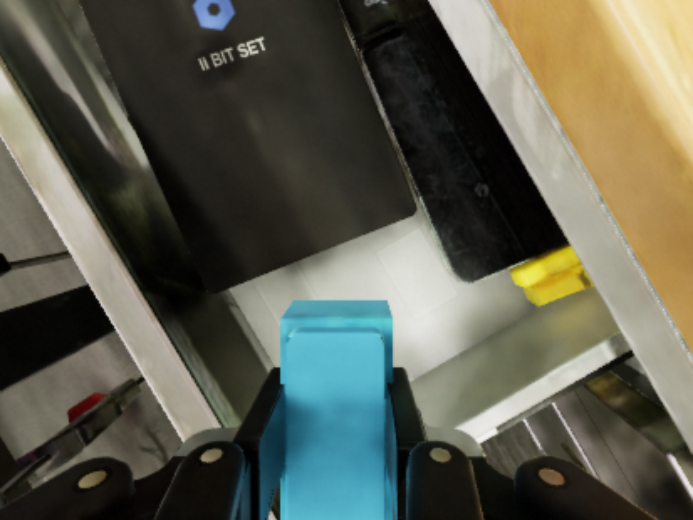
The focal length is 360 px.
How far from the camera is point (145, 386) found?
114.7cm

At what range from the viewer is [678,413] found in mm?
146

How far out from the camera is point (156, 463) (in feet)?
3.899

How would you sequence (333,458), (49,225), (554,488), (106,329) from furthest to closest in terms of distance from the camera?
(49,225) → (106,329) → (333,458) → (554,488)

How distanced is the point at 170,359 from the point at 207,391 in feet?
0.072

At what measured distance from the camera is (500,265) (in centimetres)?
20.4

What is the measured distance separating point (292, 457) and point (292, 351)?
0.028 m

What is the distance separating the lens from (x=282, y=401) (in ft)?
0.349

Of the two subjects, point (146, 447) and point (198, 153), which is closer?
point (198, 153)

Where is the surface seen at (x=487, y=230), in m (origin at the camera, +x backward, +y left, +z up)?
(-0.201, -0.080, 0.020)

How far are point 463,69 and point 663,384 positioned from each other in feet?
0.555

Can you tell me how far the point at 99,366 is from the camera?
1.142 m

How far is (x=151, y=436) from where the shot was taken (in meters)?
1.174

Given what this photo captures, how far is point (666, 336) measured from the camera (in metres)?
0.120

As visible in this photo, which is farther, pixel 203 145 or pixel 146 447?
pixel 146 447

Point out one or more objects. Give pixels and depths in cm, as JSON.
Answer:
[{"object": "black flat case", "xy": [234, 51], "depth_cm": 17.5}, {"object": "blue block", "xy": [344, 475], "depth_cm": 10.7}]

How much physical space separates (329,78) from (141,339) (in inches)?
5.99

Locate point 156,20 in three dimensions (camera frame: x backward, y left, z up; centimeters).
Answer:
(-17.2, 9.9, 12.6)
